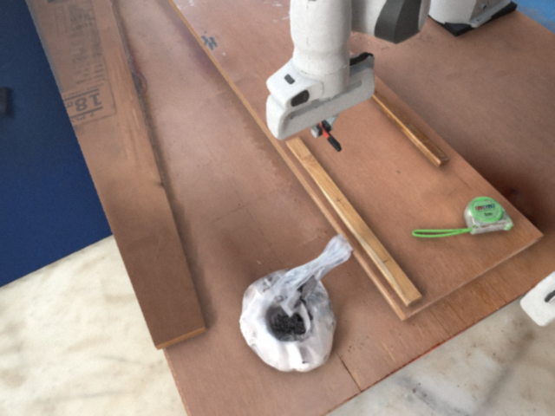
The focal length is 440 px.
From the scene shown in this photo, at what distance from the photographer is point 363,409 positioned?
0.777 metres

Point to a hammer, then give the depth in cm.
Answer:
[395,113], 95.1 cm

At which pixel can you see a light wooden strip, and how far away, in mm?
[356,230], 811 mm

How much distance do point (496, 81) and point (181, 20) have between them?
894 mm

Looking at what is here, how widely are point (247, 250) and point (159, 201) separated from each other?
22.1cm

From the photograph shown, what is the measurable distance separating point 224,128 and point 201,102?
115 millimetres

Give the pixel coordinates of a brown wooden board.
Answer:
(107, 128)

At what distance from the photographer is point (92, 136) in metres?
1.052

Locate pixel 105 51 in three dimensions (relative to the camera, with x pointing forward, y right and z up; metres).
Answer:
(1.234, -0.483, 0.439)

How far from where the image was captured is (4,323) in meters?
0.928

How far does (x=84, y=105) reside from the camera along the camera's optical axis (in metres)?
1.117

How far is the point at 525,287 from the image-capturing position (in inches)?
30.71

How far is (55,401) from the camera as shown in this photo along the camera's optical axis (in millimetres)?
831

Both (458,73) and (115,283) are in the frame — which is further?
(458,73)

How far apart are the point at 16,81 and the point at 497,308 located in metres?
1.452

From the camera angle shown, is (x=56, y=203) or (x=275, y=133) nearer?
(x=275, y=133)

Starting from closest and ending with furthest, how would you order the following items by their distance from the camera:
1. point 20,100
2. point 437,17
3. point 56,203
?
point 56,203
point 437,17
point 20,100

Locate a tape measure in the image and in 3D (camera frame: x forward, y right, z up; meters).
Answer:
[480, 215], at (0.784, 0.363, -0.013)

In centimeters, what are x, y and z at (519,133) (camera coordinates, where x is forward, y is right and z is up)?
(97.1, 53.4, 16.4)

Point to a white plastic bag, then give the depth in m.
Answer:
(274, 328), 0.746 m

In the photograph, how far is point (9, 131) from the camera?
1.243 m

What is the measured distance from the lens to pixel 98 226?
1035 mm
